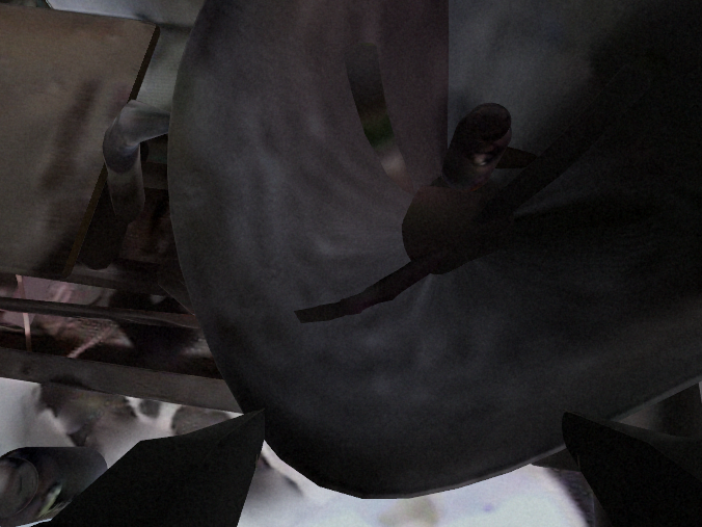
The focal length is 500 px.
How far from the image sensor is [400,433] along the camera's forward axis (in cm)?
18.2

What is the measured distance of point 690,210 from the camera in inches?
10.02

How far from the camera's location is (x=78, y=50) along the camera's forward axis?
29.6 cm

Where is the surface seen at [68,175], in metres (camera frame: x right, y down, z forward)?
(-0.148, -0.046, 0.267)

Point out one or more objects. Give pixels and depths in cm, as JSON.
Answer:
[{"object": "dark rounded cylinder", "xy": [484, 129], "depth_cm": 25.2}]

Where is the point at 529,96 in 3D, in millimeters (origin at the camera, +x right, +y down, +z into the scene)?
(113, -106, 313)

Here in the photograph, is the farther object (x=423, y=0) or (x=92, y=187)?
(x=423, y=0)

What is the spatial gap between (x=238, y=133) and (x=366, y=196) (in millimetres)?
109

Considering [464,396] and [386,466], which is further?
[464,396]

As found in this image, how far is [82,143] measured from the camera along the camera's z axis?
0.273m

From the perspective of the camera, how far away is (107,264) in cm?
33.9

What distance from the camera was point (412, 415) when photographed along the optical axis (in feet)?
0.654

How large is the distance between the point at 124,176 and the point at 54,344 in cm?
21.2

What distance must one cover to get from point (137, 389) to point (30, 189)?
160 mm

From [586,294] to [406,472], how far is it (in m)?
0.158

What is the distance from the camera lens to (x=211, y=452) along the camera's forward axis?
0.072m

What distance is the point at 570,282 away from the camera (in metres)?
0.268

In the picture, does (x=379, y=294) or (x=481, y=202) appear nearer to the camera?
(x=379, y=294)
